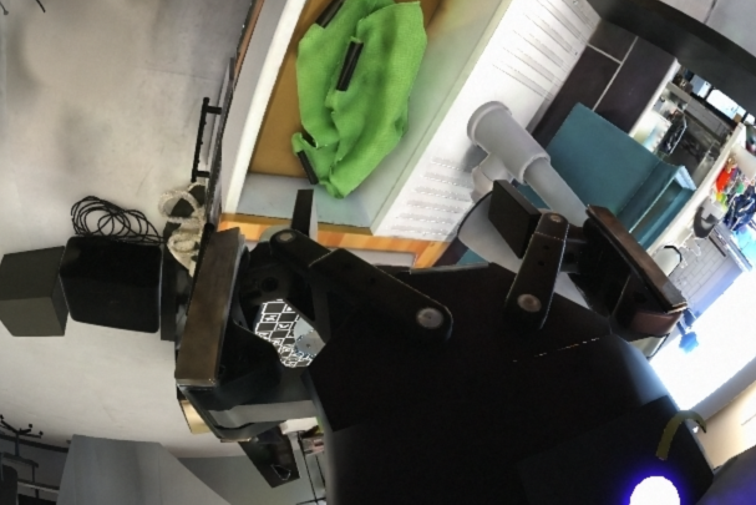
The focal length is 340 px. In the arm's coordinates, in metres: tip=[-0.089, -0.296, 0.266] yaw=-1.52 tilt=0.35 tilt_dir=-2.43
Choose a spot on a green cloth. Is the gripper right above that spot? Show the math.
Green cloth: at (363, 106)
Going straight down, the gripper lands at: (322, 60)
Error right in the image ≈ 0.038 m
Error up in the image ≈ -0.052 m
Image right, in the arm's axes = (cos(yaw), sin(yaw)) = (cos(-1.52), sin(-1.52)) = (0.051, -0.999)
Image up, in the arm's axes = (-sin(yaw), cos(yaw)) = (0.999, 0.051)
Move = error right · image right + error up · image up = 0.038 · (0.051, -0.999) + (-0.052) · (0.999, 0.051) = (-0.050, -0.041) m
Goal = tip + move = (-0.089, -0.296) + (-0.050, -0.041) = (-0.139, -0.337) m
Length of the move = √((-0.050)² + (-0.041)²) = 0.065 m
Lined up (within 0.02 m)? 0.065 ≥ 0.02, so no
